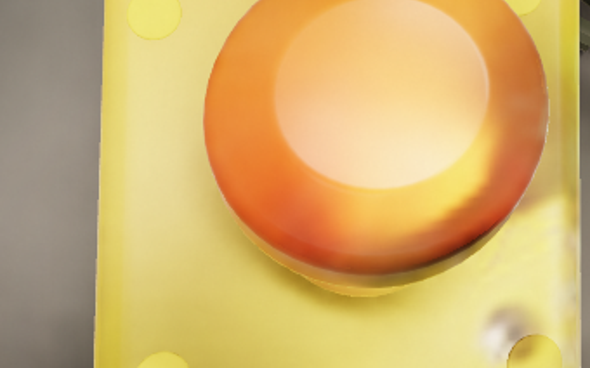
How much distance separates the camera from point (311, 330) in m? about 0.143 m
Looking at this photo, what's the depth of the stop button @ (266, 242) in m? about 0.114 m
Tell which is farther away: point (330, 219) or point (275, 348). point (275, 348)
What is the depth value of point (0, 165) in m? about 0.201 m
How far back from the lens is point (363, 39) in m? about 0.111 m
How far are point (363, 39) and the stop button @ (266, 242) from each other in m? about 0.025 m
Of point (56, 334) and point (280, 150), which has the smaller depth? point (280, 150)
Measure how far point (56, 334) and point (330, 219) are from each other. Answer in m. about 0.102 m
